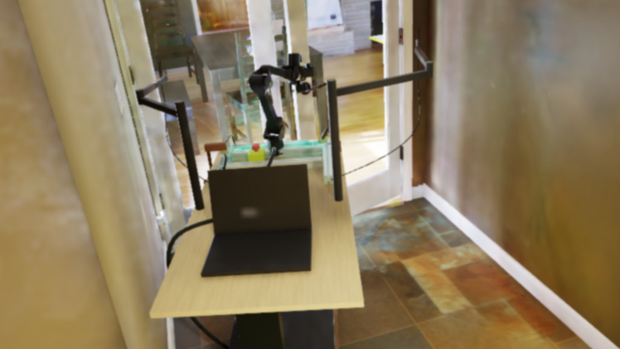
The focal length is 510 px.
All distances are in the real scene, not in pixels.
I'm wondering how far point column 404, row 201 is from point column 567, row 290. approx. 132 cm
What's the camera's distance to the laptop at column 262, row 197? approx. 174 cm
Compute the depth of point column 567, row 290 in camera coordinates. approx. 224 cm
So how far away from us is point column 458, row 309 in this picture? approx. 243 cm
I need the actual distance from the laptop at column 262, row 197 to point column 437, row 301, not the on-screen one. approx. 122 cm
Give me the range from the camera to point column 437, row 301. approx. 249 cm
